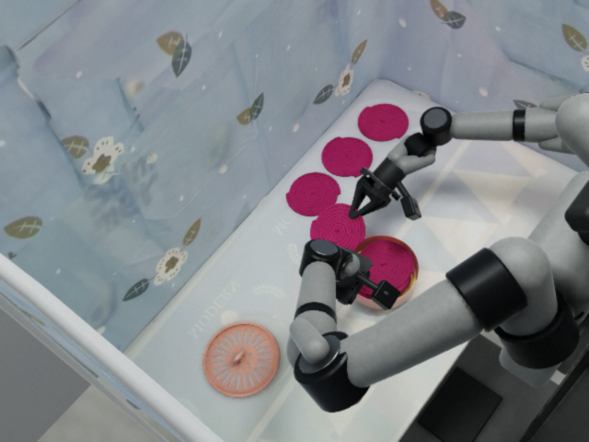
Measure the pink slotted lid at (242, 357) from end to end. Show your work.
Physical size ≈ 16.3 cm
Opposite edges: (213, 387), (269, 331)
Size in the image = √((269 - 213)² + (387 - 331)²) = 79 px
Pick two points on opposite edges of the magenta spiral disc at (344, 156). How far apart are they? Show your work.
Physical size ≈ 12.6 cm
Opposite edges: (321, 155), (372, 158)
Size in the image = √((372 - 321)² + (158 - 155)²) = 51 px
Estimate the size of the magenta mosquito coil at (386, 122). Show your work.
Physical size ≈ 12.5 cm
Opposite edges: (358, 122), (408, 122)
Size in the image = 408 - 358 = 50 px
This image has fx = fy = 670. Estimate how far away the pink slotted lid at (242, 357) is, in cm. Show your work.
Distance = focal length · physical size / size in the image = 670 · 16.3 / 79 = 138.2 cm
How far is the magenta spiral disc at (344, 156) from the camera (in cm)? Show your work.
Distance = focal length · physical size / size in the image = 670 · 12.6 / 51 = 165.5 cm
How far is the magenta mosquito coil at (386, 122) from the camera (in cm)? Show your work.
Distance = focal length · physical size / size in the image = 670 · 12.5 / 50 = 167.5 cm
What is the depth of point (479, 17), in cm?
140.3
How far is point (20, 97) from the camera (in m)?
0.89
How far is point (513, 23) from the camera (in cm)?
135.4
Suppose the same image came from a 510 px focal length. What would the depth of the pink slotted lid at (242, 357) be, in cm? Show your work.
Distance = focal length · physical size / size in the image = 510 · 16.3 / 79 = 105.2 cm
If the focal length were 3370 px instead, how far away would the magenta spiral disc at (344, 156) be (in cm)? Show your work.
Distance = focal length · physical size / size in the image = 3370 · 12.6 / 51 = 832.6 cm
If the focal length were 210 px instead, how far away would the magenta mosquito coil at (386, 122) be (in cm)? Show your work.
Distance = focal length · physical size / size in the image = 210 · 12.5 / 50 = 52.5 cm
